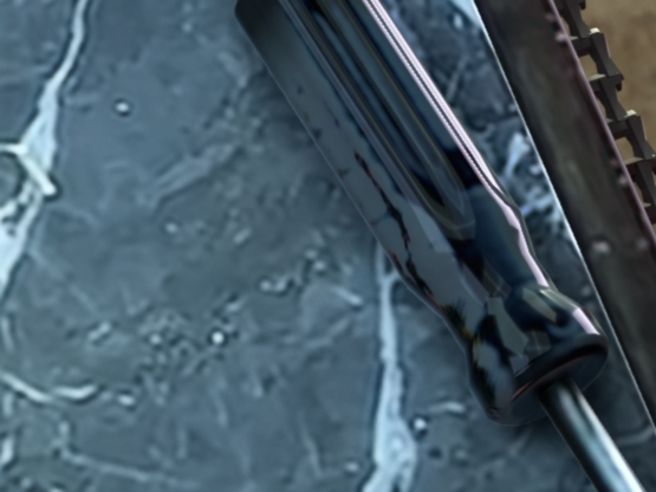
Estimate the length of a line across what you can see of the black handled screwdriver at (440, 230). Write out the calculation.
Physical size ~ 2.0 cm
Endpoints: (392, 263), (504, 188)
Size in pixels = sqrt((504 - 392)**2 + (263 - 188)**2) = 135 px
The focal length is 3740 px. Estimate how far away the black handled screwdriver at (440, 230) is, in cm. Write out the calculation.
Distance = focal length * physical size / size in pixels = 3740 * 2.0 / 135 = 55.4 cm
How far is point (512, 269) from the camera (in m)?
0.54
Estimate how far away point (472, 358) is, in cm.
53.8
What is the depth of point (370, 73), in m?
0.55
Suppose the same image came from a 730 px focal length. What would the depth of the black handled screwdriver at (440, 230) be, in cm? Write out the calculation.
Distance = focal length * physical size / size in pixels = 730 * 2.0 / 135 = 10.8 cm
